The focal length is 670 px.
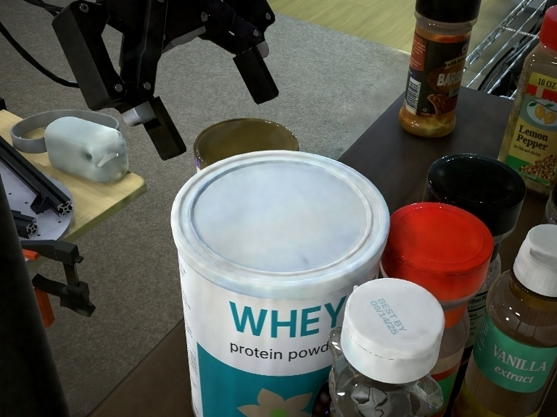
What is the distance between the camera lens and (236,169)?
0.347 m

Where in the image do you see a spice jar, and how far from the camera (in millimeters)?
(433, 58), 589 millimeters

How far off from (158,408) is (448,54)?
385mm

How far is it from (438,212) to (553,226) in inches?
2.15

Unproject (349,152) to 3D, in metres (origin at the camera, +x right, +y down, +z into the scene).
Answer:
(0.066, -0.052, 0.616)

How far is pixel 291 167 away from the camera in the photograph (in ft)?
1.146

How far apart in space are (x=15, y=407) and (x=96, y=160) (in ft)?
2.982

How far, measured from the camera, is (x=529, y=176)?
561 millimetres

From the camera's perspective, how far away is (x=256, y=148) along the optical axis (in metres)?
0.434

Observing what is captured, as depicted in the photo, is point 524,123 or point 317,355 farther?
point 524,123

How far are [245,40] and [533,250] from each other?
246 mm

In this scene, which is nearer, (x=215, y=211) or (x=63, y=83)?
(x=215, y=211)

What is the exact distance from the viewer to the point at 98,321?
1808mm

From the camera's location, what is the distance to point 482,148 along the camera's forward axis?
0.626 m

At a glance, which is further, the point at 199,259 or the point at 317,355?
the point at 317,355

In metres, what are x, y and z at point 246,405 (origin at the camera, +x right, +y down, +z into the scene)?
(-0.016, 0.099, 0.335)

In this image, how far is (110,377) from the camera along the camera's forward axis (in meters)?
1.670

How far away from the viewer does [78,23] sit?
1.212ft
